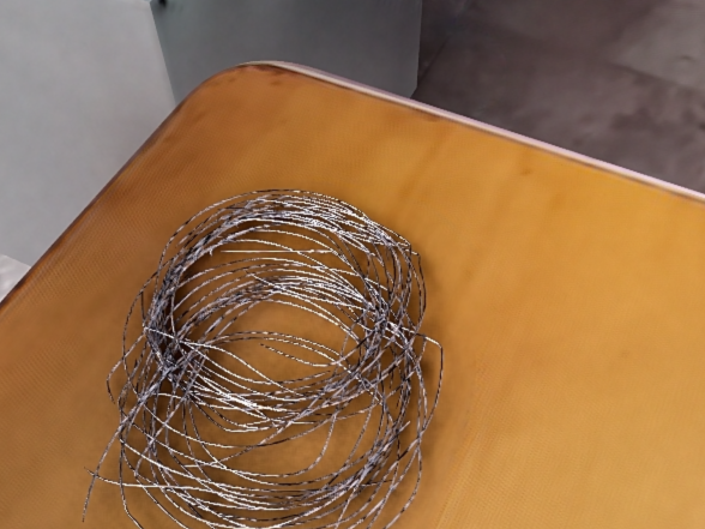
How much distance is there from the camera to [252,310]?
271mm

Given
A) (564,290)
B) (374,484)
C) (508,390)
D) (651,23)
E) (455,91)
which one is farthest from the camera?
(651,23)

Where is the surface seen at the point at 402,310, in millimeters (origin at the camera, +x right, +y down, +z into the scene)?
(16, 15, 265)

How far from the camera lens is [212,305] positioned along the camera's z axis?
273mm

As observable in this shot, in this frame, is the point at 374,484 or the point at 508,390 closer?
the point at 374,484

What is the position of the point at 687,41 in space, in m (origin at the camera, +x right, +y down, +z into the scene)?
(0.512, -0.340, 1.231)

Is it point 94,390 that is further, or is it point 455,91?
point 455,91

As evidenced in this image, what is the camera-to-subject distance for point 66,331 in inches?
10.52

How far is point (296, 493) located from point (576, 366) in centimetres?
9.7

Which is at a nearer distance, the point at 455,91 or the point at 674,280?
the point at 674,280

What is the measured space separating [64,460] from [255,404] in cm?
5.9

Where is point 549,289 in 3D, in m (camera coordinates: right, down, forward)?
(0.067, 0.009, 0.274)

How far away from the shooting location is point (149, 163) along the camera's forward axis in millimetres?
311

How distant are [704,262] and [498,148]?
8.7cm

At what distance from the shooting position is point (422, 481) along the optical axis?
235 mm

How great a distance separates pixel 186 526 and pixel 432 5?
1178 mm

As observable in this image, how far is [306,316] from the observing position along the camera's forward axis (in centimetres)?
26.9

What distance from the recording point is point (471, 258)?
11.12 inches

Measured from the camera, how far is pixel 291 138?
318 millimetres

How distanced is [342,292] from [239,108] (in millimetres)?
102

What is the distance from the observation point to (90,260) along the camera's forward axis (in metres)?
0.284

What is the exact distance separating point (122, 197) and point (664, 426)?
0.203m

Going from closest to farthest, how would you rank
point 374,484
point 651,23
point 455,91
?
point 374,484
point 455,91
point 651,23
